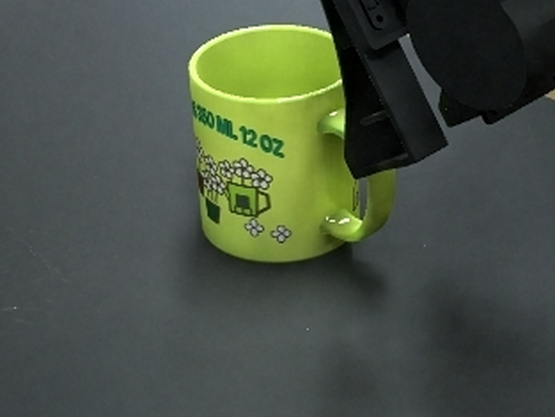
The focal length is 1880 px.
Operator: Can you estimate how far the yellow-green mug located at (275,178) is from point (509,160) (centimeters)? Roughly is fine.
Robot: It comes to 17 cm.
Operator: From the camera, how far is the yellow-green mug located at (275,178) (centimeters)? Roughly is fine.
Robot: It's about 94 cm away.
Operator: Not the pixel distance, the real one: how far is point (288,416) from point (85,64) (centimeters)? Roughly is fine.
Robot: Just about 39 cm.
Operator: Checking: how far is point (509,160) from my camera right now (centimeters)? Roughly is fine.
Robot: Its depth is about 105 cm.
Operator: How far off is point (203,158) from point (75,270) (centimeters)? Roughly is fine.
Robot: Roughly 9 cm.
